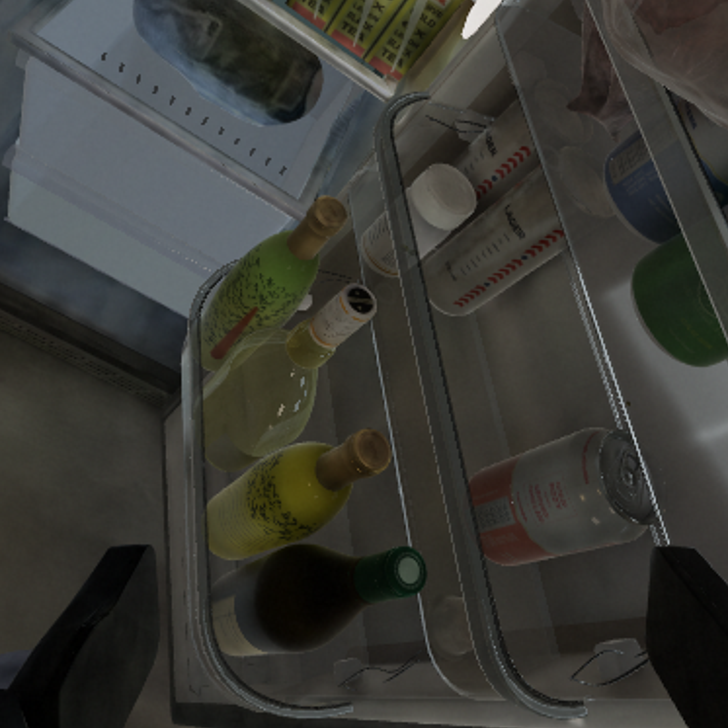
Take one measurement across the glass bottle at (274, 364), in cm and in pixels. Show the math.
Real size ~ 7.9 cm
Edge pixels: (244, 339), (314, 396)
Size in pixels = sqrt((314 - 244)**2 + (396 - 339)**2) = 90 px
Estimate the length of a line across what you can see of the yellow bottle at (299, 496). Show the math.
Real size ~ 6.5 cm
Edge pixels: (276, 451), (316, 530)
Size in pixels = sqrt((316 - 276)**2 + (530 - 451)**2) = 89 px
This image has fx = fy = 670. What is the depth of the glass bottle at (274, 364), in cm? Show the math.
Distance from the camera = focal length * real size / size in pixels = 670 * 7.9 / 90 = 58.8 cm
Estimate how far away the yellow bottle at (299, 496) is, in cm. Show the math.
Distance from the camera = focal length * real size / size in pixels = 670 * 6.5 / 89 = 48.9 cm
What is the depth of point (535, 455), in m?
0.407
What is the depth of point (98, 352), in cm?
120.1
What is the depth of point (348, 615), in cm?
43.4
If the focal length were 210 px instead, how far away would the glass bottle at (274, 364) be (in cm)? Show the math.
Distance from the camera = focal length * real size / size in pixels = 210 * 7.9 / 90 = 18.4 cm
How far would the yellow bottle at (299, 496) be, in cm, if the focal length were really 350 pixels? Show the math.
Distance from the camera = focal length * real size / size in pixels = 350 * 6.5 / 89 = 25.6 cm
